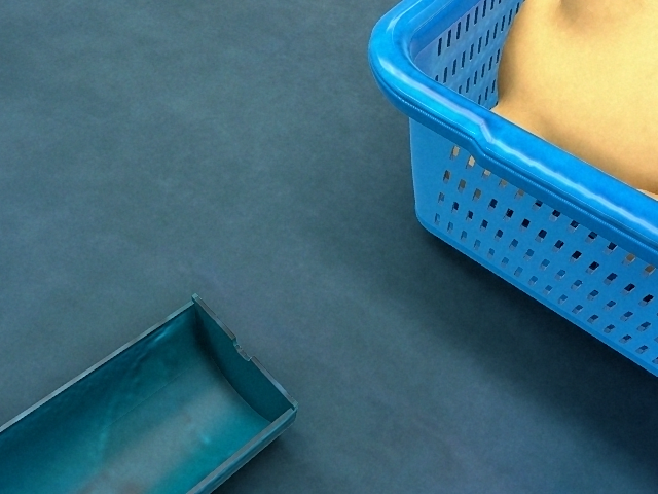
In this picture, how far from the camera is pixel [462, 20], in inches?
Roughly 11.1 in.
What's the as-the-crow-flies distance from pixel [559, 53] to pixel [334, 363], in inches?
Roughly 6.5 in.
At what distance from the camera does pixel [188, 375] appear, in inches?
Roughly 10.5 in.
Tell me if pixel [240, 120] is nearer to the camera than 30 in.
Yes.
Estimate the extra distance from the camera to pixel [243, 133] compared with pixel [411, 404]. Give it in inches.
Roughly 3.3 in.
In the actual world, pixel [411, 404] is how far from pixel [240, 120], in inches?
Roughly 7.1 in.
